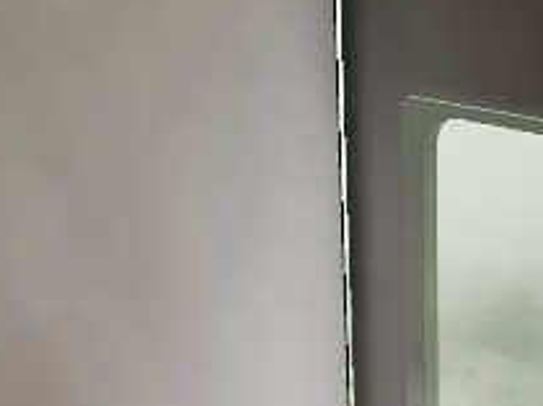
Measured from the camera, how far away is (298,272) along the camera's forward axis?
471 mm

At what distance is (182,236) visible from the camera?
418 millimetres

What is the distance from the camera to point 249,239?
1.460 feet

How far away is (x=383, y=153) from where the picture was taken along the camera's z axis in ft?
1.562

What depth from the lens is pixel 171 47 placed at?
39.8 centimetres

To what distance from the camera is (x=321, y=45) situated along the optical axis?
457 millimetres

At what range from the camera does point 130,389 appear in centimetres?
41.1

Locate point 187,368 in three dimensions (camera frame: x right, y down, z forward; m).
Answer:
(-0.025, 0.050, 0.432)

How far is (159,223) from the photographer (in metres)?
0.408

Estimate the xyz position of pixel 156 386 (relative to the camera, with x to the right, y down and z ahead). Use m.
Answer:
(-0.034, 0.054, 0.421)

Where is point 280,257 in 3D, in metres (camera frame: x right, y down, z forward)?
(0.003, 0.017, 0.461)

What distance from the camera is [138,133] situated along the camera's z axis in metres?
0.393
